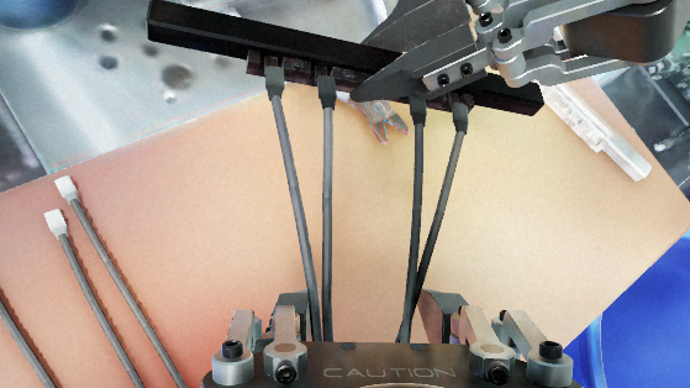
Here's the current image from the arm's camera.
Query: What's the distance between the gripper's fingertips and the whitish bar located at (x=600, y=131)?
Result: 0.296 m.
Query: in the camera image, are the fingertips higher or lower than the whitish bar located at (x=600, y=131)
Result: Lower.
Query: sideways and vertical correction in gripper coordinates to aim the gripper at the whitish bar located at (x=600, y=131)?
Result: Right 0.207 m, up 0.085 m.
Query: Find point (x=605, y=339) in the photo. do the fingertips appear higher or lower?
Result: Higher.
